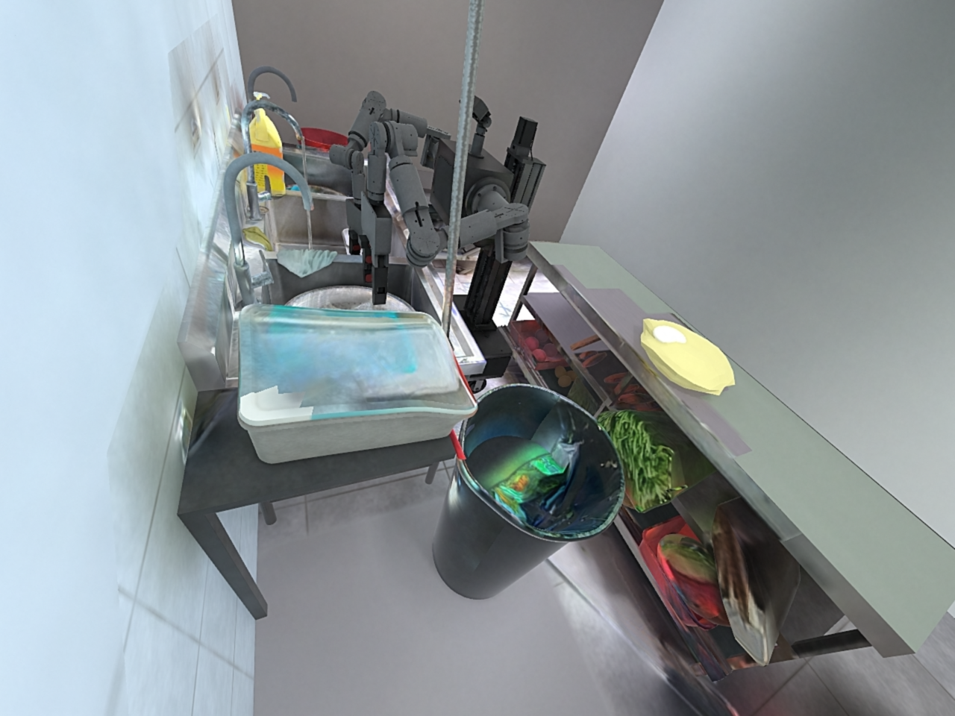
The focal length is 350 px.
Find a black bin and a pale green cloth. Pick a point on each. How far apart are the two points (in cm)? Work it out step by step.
Black bin: pixel (560, 482), depth ≈ 110.8 cm
Pale green cloth: pixel (301, 266), depth ≈ 121.8 cm
Gap in the image plane ≈ 113.8 cm
Depth gap = 121.8 - 110.8 = 11.0 cm
Total distance = sqrt(gap in the image plane^2 + depth gap^2) = sqrt(113.8^2 + 11.0^2) = 114.3 cm
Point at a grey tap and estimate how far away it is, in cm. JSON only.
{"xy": [252, 159], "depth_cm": 76.3}
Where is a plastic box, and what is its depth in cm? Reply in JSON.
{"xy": [404, 424], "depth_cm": 70.9}
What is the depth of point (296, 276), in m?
1.255
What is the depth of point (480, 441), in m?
1.156
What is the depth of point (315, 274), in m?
1.278
